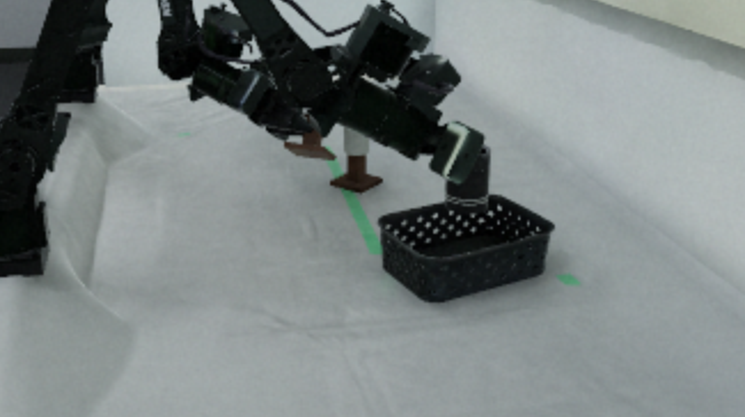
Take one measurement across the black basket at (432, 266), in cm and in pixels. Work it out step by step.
Actual size ≈ 21.4 cm
Opposite edges: (382, 264), (554, 229)
Size in pixels = √((554 - 382)² + (264 - 229)²) = 176 px
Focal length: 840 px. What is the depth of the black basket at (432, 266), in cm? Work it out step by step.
Depth = focal length · actual size / size in pixels = 840 · 21.4 / 176 = 102.1 cm
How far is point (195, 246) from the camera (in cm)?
111.0
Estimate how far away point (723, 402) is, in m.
0.794
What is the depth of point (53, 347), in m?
0.800
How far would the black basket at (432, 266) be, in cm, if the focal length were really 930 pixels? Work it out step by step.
Depth = focal length · actual size / size in pixels = 930 · 21.4 / 176 = 113.1 cm
